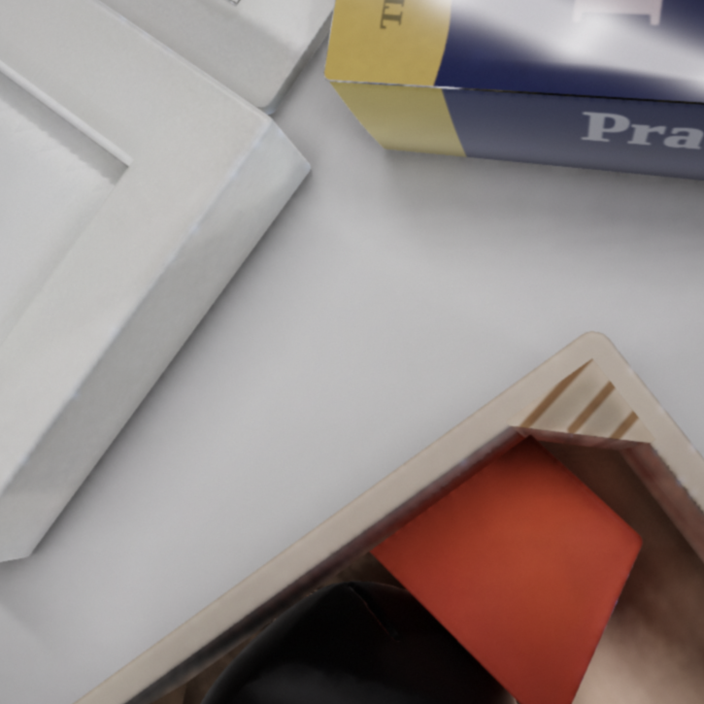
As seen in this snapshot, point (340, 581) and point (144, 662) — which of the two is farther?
point (340, 581)

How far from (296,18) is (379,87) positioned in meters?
0.057

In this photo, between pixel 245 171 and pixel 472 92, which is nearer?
pixel 472 92

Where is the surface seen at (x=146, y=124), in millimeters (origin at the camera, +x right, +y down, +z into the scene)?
(-43, -48, 171)

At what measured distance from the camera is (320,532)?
0.386ft

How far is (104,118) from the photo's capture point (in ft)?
0.571

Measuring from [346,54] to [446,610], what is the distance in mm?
100

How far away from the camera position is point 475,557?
131 mm

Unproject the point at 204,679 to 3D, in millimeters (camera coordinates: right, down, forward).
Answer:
(-33, 72, 180)

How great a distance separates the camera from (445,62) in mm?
144

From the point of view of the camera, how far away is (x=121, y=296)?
0.167m

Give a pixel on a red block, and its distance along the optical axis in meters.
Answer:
(530, 519), 0.129 meters

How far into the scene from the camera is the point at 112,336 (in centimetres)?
16.7

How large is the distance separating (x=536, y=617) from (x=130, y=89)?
0.133m

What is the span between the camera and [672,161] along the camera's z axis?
6.33 inches

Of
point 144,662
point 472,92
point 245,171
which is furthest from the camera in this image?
point 245,171

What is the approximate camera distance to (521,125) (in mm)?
156

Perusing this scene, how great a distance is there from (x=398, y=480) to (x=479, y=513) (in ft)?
0.074
